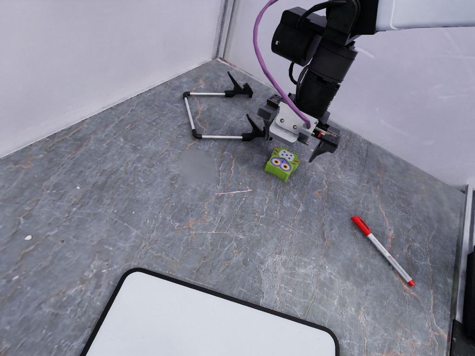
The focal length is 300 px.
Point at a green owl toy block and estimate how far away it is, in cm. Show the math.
Position in the image: (279, 162)
Opposite edges: (270, 156), (295, 169)
Size in the image = √((295 - 270)² + (169 - 156)²) = 28 px
Physical size ≈ 5.8 cm
Depth = focal length · physical size / size in the image = 300 · 5.8 / 28 = 62.1 cm
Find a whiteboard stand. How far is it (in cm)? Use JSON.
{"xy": [228, 94], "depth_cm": 72.2}
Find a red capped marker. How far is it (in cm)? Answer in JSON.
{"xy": [363, 228], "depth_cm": 53.4}
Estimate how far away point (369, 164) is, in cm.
67.9
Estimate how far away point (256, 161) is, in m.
0.601
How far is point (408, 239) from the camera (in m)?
0.554
